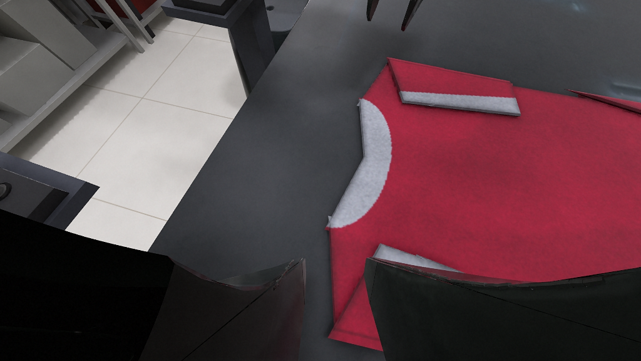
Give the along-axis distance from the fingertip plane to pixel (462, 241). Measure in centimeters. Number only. 5.3
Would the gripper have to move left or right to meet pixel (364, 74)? right
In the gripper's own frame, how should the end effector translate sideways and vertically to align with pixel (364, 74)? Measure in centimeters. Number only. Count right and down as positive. [4.4, -7.9]
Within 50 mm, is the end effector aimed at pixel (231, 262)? No.
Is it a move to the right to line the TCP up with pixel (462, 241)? Yes.
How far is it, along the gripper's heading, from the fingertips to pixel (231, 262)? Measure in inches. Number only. 1.8
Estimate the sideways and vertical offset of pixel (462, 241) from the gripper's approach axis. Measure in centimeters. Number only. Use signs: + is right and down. [10.3, 4.0]
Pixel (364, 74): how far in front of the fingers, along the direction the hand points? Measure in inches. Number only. 7.9
